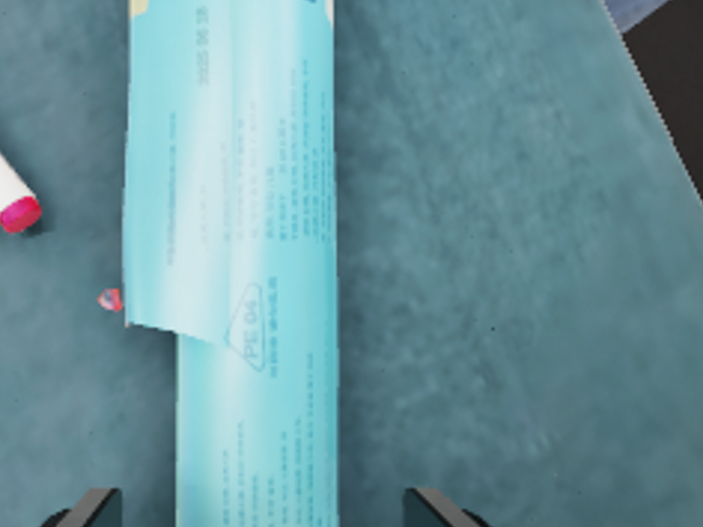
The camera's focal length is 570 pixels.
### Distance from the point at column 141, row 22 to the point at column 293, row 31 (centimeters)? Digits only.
4.3

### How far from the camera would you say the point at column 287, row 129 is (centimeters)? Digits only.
14.6

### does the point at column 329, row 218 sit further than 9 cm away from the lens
Yes.

